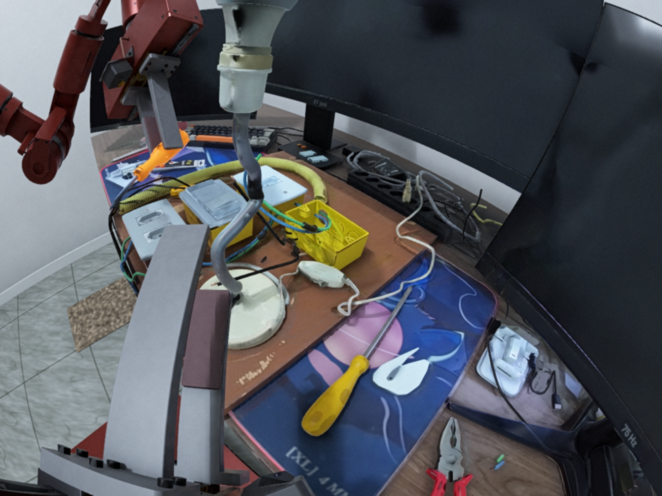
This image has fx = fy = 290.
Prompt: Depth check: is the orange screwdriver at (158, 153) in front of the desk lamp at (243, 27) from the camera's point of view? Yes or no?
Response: no

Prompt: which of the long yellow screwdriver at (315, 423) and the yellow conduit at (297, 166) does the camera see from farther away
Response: the yellow conduit

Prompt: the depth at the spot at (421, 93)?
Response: 30.9 centimetres

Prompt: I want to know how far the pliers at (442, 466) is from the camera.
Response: 21.5 centimetres

